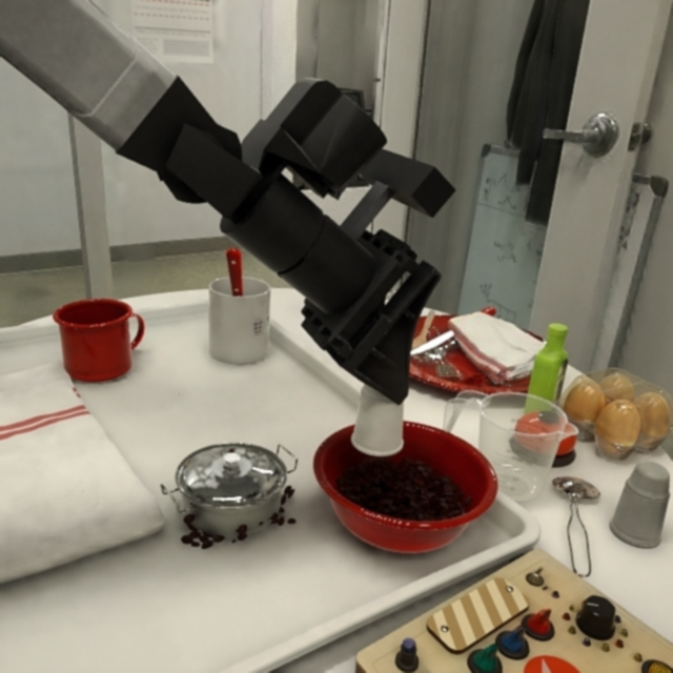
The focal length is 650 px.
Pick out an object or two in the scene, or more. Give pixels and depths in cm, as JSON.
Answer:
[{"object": "container", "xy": [379, 434], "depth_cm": 54.8}, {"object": "steel ladle", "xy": [593, 488], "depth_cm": 65.1}, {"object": "red utensil", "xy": [232, 267], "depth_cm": 79.1}, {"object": "red mug", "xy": [102, 352], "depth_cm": 78.0}, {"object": "red bowl", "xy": [431, 509], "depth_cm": 60.4}]

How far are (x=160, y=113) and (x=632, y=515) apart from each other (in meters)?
0.51

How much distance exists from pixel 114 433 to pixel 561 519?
46.4 centimetres

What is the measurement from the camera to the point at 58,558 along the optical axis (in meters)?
0.51

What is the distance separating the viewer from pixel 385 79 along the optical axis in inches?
81.24

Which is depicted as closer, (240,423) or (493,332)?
(240,423)

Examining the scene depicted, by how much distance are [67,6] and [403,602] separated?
0.43m

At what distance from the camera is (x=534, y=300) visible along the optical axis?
167.0 cm

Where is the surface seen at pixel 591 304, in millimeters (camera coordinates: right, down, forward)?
(597, -75, 1528)

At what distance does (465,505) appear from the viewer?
0.59m

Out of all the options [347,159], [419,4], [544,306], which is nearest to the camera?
[347,159]

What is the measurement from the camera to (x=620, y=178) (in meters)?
1.41

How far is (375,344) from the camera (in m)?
0.48

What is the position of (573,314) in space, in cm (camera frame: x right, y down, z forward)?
(57.3, -5.2, 157.8)

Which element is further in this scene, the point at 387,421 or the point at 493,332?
the point at 493,332

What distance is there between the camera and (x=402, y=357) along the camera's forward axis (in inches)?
20.39

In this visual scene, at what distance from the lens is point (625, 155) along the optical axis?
4.576 feet

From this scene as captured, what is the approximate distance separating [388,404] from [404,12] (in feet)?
5.68
